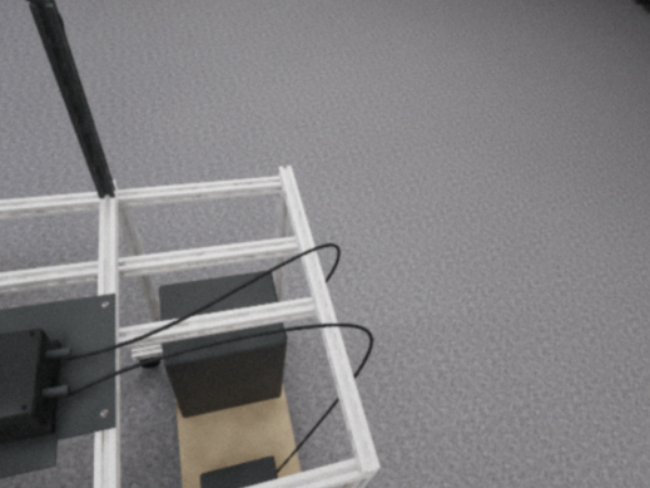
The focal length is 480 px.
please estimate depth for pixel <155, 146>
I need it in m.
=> 1.61
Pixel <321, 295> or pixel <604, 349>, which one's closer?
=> pixel <321, 295>
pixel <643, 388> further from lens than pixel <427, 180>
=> No
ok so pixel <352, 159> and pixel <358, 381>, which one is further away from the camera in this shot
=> pixel <352, 159>
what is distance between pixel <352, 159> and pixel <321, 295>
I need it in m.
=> 1.11
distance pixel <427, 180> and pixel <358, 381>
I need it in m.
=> 0.79
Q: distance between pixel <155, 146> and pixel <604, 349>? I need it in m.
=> 1.50
